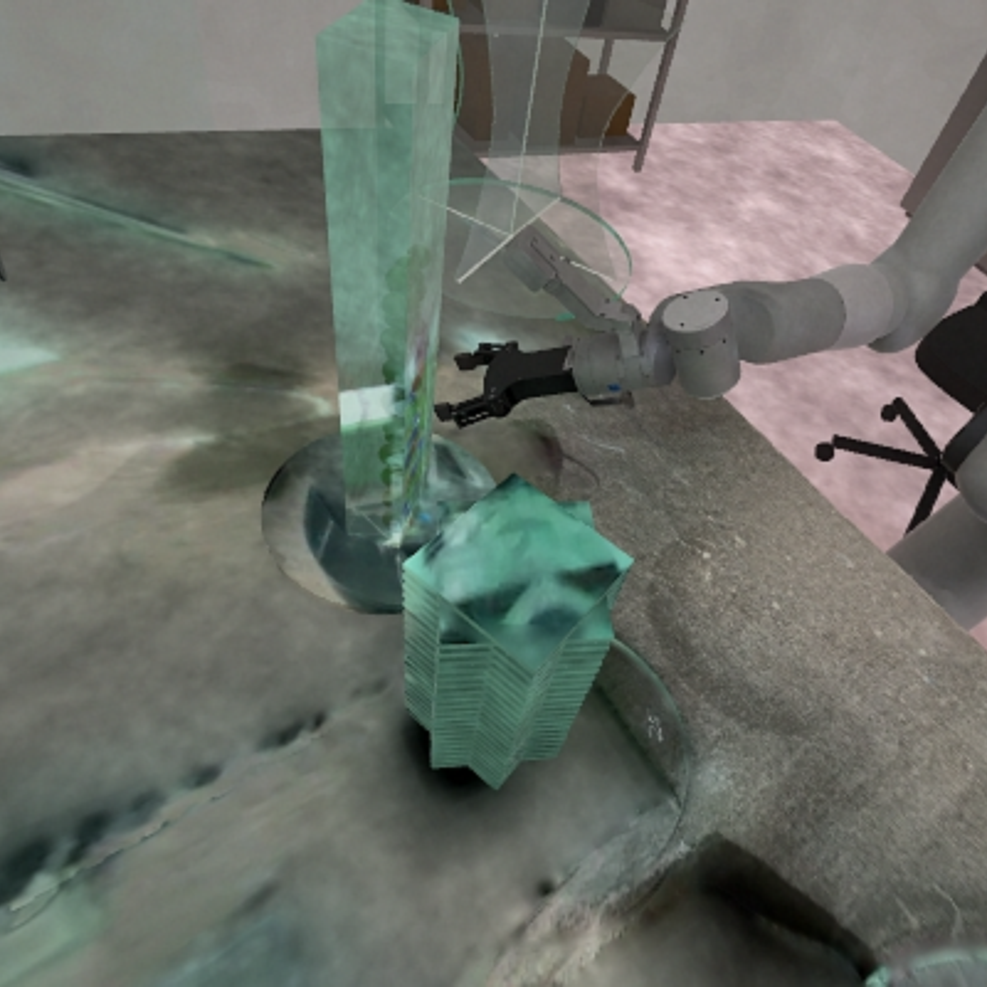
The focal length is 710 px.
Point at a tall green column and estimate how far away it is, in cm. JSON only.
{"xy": [336, 487], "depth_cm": 63.2}
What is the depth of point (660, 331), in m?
0.633
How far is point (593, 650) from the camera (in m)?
0.384
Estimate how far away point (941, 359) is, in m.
1.660
